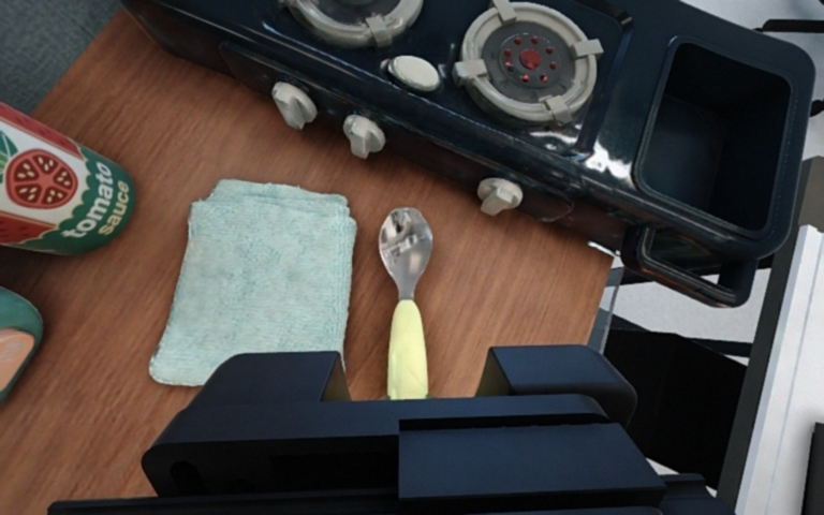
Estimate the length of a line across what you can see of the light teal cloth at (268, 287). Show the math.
Actual span ≈ 9.8 cm
Edge pixels: (178, 280), (349, 294)
Span in pixels = sqrt((349 - 178)^2 + (294 - 280)^2) = 172 px
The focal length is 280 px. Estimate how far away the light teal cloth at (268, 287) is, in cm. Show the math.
Distance from the camera = focal length * actual span / span in pixels = 280 * 9.8 / 172 = 16.0 cm
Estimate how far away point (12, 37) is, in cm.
17.3
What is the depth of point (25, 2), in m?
0.17
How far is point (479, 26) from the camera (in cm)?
16.5
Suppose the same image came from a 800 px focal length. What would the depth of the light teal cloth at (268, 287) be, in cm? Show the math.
Distance from the camera = focal length * actual span / span in pixels = 800 * 9.8 / 172 = 45.6 cm
